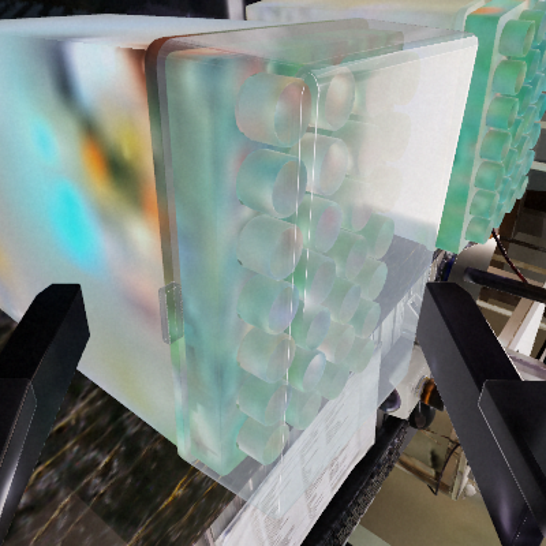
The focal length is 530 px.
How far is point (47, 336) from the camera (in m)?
0.11
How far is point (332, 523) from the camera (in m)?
0.71
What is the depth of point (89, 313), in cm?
17.4
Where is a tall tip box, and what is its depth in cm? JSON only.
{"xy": [247, 352], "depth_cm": 12.5}
